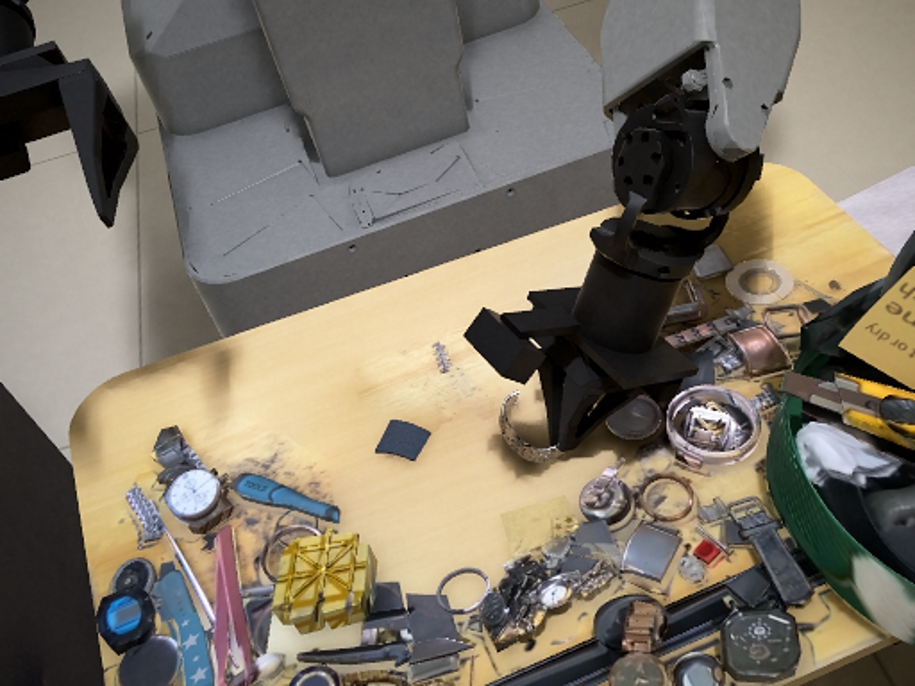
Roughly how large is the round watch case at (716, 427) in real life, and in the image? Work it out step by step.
Physical size ~ 6.3 cm
Edges: (667, 427), (760, 427)
Apparent size = 760 - 667 = 93 px
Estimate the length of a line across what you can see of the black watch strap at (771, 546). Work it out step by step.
Physical size ~ 8.0 cm
Edges: (740, 498), (807, 600)
Apparent size = sqrt((807 - 740)**2 + (600 - 498)**2) = 122 px
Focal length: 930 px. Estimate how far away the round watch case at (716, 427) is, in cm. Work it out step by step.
Depth = focal length * physical size / apparent size = 930 * 6.3 / 93 = 63.0 cm
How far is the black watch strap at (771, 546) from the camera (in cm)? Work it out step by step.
Depth = focal length * physical size / apparent size = 930 * 8.0 / 122 = 61.0 cm
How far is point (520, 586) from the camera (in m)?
0.593
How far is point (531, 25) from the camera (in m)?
1.129
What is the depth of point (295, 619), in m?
0.595
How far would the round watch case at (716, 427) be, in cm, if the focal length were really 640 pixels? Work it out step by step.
Depth = focal length * physical size / apparent size = 640 * 6.3 / 93 = 43.4 cm
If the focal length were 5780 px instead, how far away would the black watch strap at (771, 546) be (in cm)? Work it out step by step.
Depth = focal length * physical size / apparent size = 5780 * 8.0 / 122 = 379.0 cm
